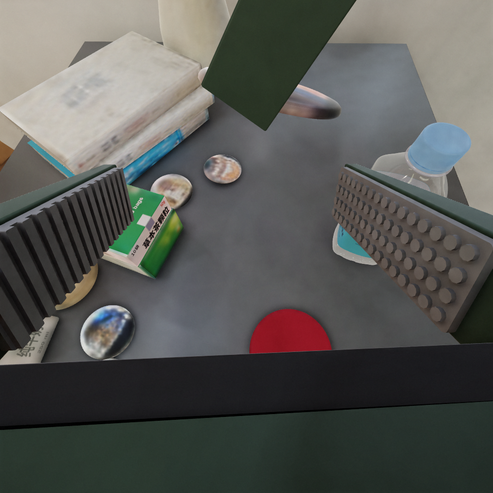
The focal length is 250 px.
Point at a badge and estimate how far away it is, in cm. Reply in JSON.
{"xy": [230, 173], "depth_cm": 36.7}
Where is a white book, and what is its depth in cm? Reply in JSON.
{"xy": [51, 117], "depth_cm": 31.8}
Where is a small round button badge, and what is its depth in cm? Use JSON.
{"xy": [101, 327], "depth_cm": 27.7}
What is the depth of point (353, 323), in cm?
27.9
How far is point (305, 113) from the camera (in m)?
0.084
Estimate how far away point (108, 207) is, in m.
0.084
